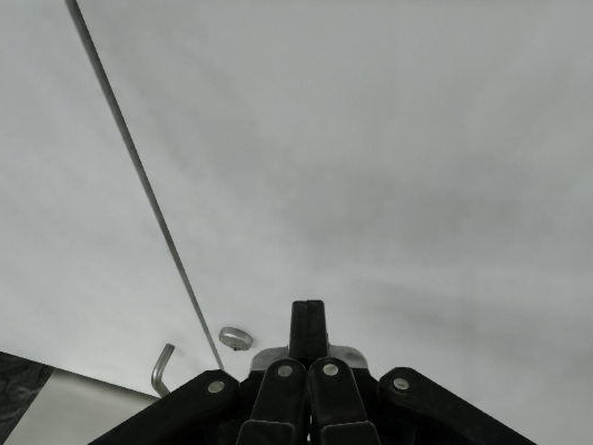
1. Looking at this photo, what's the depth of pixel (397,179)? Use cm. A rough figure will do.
13 cm.
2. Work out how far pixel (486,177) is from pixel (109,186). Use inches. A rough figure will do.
I get 6 in.
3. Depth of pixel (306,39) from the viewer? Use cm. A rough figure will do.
Close to 10 cm.
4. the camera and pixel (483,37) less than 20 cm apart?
yep
